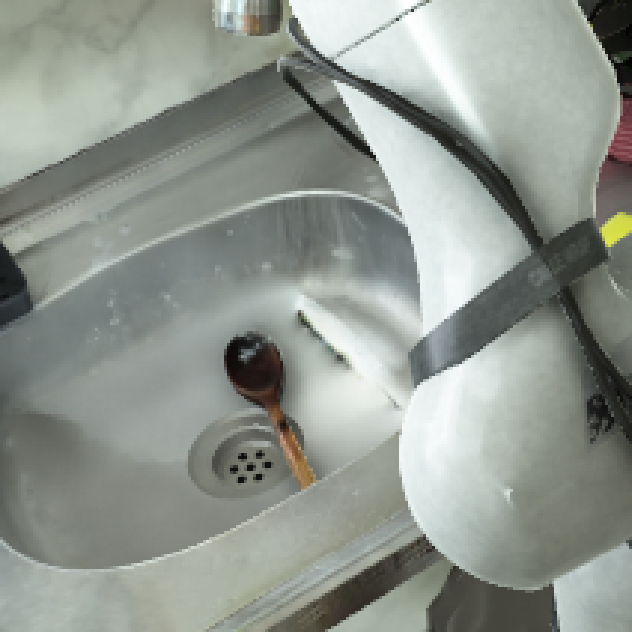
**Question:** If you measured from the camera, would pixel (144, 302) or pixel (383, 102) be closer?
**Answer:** pixel (383, 102)

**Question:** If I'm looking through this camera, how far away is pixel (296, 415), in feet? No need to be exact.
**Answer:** 4

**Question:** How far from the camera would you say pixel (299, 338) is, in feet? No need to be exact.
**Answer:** 5

